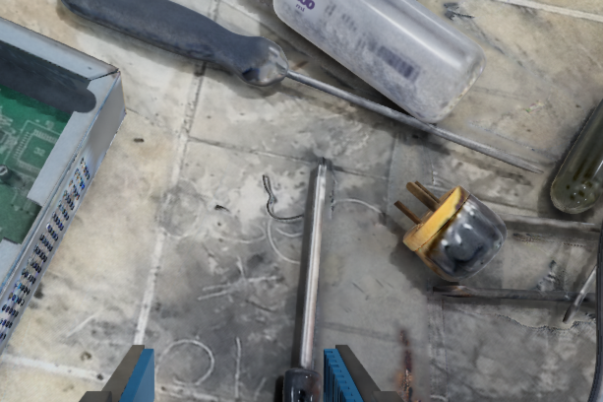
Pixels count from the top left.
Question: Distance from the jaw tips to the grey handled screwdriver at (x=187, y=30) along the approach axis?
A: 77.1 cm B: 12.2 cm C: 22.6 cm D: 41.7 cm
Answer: B: 12.2 cm

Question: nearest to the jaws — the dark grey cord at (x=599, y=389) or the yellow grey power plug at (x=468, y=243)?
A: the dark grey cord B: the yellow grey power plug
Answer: B: the yellow grey power plug

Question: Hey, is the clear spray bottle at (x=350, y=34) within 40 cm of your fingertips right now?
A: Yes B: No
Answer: A: Yes

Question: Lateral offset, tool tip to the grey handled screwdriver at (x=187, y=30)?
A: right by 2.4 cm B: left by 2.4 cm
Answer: B: left by 2.4 cm

